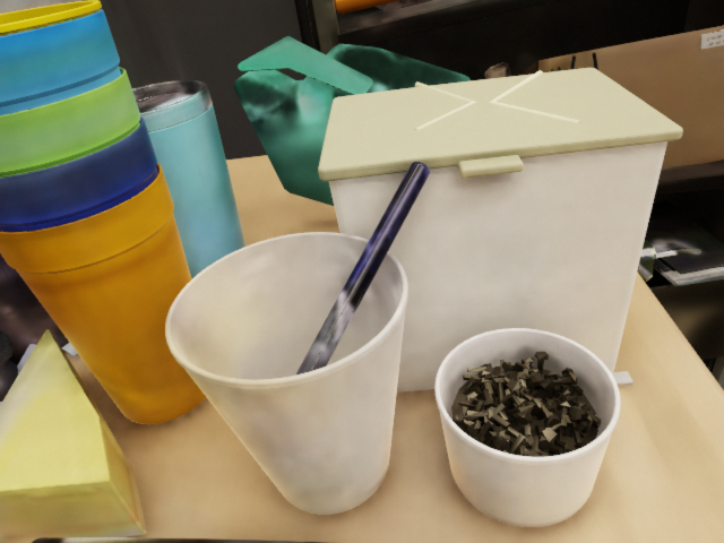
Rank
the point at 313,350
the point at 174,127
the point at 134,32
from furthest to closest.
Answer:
the point at 134,32
the point at 174,127
the point at 313,350

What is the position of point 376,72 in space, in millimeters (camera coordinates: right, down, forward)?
(11, -157, 411)

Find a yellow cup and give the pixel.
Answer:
[13,18]

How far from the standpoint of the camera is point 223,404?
0.653 ft

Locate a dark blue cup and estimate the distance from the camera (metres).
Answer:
(131, 170), 0.248 metres

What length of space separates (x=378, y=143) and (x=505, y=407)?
14.0 cm

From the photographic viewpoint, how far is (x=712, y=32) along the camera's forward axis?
2.977 ft

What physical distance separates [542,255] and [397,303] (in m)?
0.084

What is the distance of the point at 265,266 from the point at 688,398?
243 millimetres

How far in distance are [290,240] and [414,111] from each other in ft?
0.321

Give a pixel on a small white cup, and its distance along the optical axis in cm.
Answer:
(523, 380), 25.5 cm

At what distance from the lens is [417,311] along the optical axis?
28.4 centimetres

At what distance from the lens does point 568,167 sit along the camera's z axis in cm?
23.5

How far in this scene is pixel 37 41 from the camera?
0.203 metres

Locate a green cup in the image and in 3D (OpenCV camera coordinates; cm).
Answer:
[85, 129], at (-12.0, -6.1, 22.5)

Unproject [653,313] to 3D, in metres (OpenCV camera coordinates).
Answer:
(0.195, 0.028, 0.348)

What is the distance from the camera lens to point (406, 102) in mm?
297

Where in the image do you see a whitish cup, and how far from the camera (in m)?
(312, 428), 0.201 m

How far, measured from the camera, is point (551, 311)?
283 millimetres

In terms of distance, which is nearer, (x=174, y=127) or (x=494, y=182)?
(x=494, y=182)

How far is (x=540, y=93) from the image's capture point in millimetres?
283

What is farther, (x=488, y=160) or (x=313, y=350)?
(x=488, y=160)
